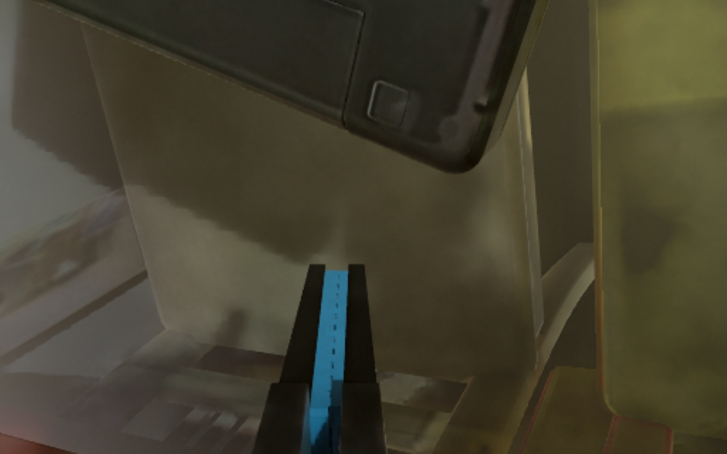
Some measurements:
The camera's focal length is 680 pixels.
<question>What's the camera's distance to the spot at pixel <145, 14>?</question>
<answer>23.1cm.</answer>
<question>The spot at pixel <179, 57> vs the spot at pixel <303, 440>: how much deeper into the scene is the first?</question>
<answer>13.8cm.</answer>
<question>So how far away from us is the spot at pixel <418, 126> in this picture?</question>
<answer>20.1cm.</answer>
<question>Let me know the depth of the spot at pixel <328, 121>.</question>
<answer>21.9cm.</answer>
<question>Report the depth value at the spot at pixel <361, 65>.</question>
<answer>20.2cm.</answer>
